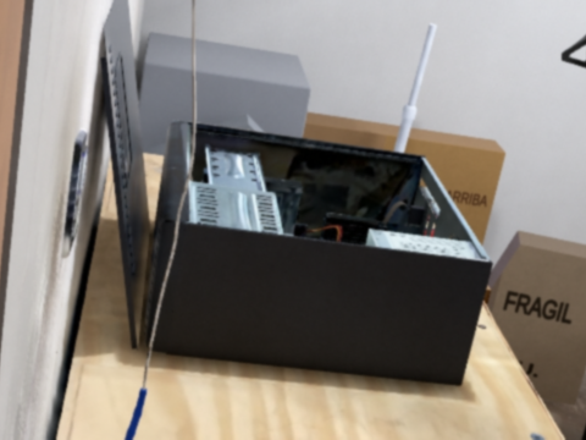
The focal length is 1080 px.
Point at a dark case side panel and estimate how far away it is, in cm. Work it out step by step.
Pixel: (114, 37)
Edge pixels: (112, 5), (141, 310)
Size in pixels = √((141 − 112)² + (310 − 5)²) = 306 px
True size ≈ 39.8 cm
Depth = focal length × true size / size in pixels = 1080 × 39.8 / 306 = 140.5 cm
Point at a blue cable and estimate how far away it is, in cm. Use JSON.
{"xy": [132, 434], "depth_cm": 104.9}
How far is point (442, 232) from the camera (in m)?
1.57
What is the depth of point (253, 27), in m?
3.53
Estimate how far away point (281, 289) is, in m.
1.32
